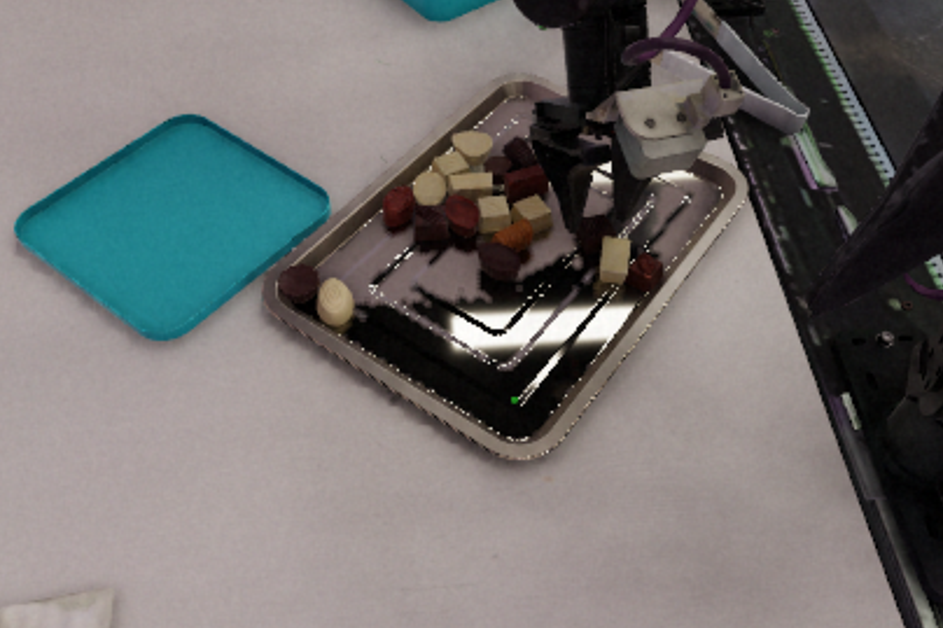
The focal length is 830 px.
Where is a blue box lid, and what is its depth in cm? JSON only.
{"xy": [185, 173], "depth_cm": 69.4}
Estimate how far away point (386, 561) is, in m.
0.510
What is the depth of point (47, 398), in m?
0.569
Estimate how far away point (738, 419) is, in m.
0.576
